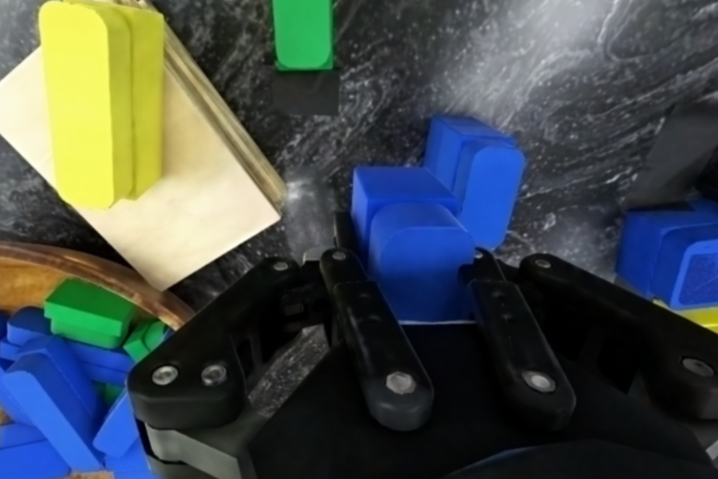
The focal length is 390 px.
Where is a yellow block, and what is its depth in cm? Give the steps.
Pixel: (94, 51)
Edge pixels: (101, 1), (101, 209)
Apparent span = 209 - 1 = 208 px
Real span ≈ 9.6 cm
Depth = focal length * real span / apparent span = 390 * 9.6 / 208 = 18.0 cm
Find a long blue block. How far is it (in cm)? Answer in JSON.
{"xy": [56, 374], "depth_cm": 32.8}
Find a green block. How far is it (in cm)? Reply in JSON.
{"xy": [301, 23], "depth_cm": 19.7}
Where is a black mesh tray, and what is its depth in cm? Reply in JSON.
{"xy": [711, 189], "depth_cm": 30.4}
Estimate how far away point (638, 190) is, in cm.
31.8
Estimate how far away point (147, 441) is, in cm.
8.7
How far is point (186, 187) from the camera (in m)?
0.254
